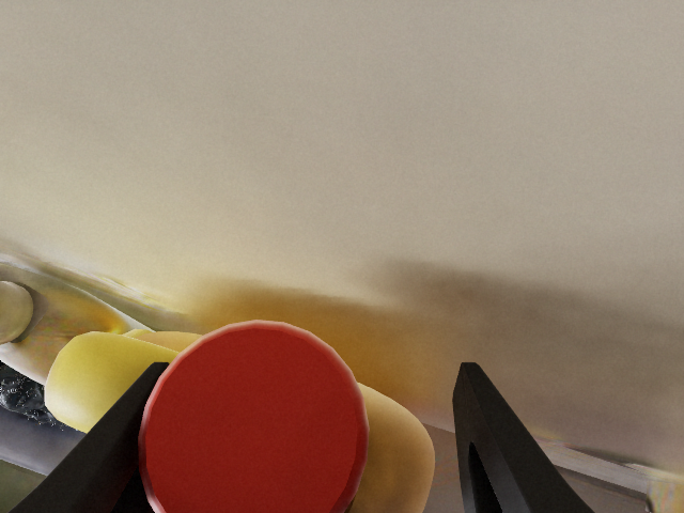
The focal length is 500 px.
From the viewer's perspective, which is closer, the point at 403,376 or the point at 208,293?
the point at 208,293

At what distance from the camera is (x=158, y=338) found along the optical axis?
218 millimetres

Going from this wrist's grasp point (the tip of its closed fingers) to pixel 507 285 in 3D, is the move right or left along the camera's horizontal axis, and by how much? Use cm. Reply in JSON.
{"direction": "right", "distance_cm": 3.3}

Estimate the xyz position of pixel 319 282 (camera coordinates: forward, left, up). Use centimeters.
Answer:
(11.5, 0.5, -0.6)

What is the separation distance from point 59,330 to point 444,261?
21.5 cm

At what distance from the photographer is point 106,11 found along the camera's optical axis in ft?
0.160

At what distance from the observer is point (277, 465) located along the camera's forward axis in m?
0.078

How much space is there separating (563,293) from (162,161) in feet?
0.218

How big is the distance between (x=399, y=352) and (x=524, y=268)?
92 millimetres

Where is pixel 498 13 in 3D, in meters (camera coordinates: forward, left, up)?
(0.036, -0.011, 0.018)

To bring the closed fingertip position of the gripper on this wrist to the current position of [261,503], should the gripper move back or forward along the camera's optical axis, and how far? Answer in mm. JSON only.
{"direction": "back", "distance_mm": 30}

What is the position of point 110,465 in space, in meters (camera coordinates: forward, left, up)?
(0.078, 0.036, -0.033)

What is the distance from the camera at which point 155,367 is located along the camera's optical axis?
0.325 feet

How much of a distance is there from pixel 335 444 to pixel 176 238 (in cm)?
6.3

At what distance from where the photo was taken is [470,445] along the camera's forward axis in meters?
0.096

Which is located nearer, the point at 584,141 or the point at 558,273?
the point at 584,141

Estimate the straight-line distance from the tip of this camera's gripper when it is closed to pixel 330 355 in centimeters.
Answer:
2.4

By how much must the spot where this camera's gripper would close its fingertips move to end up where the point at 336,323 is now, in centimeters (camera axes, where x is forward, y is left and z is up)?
(4.3, -0.4, 0.6)

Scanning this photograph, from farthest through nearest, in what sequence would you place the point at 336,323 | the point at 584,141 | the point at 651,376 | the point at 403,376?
the point at 403,376 > the point at 336,323 > the point at 651,376 > the point at 584,141

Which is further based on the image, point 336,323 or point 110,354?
point 336,323

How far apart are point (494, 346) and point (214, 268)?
0.074 m

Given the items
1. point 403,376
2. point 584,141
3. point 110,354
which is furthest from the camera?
point 403,376

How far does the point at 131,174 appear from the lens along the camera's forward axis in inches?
3.44

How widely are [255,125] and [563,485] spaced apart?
6.5 cm

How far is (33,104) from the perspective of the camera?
7.3 cm

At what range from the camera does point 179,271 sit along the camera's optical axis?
150mm

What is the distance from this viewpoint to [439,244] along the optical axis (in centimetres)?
7.6
